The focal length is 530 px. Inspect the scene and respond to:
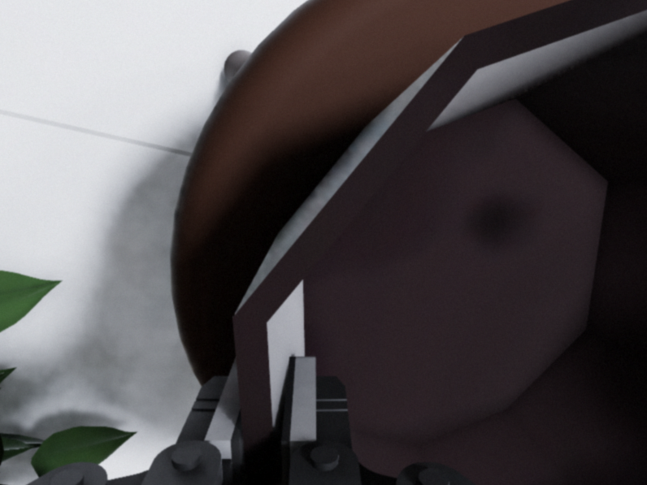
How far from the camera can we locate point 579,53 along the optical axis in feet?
0.39

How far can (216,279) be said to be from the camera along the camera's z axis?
16.4 cm

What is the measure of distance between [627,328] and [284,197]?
0.501 feet

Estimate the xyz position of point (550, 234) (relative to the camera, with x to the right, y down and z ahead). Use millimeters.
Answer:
(85, -3, 197)

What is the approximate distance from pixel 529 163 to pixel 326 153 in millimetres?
73

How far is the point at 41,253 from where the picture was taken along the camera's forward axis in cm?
31.8

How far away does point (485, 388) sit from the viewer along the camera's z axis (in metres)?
0.22

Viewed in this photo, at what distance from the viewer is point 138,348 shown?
365 millimetres

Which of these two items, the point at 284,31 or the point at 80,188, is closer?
the point at 284,31

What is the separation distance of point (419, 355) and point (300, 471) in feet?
0.38

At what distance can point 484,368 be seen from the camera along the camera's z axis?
8.42 inches

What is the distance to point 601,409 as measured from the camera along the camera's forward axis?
0.21 m

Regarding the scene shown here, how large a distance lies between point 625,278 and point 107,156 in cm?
27.3

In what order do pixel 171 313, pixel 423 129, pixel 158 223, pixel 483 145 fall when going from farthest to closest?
pixel 171 313, pixel 158 223, pixel 483 145, pixel 423 129

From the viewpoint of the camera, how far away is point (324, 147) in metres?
0.16

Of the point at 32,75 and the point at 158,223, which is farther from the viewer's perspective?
the point at 158,223

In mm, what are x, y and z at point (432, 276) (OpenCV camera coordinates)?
(38, 12, 186)

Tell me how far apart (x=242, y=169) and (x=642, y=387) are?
0.589 feet

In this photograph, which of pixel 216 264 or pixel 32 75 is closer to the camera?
pixel 216 264

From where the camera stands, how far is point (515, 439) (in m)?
0.22

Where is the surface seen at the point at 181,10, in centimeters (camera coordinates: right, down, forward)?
(-7.9, -12.9, 29.3)

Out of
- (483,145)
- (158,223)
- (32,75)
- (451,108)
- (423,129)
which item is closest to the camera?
(423,129)

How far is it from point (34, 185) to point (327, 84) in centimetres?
22.5
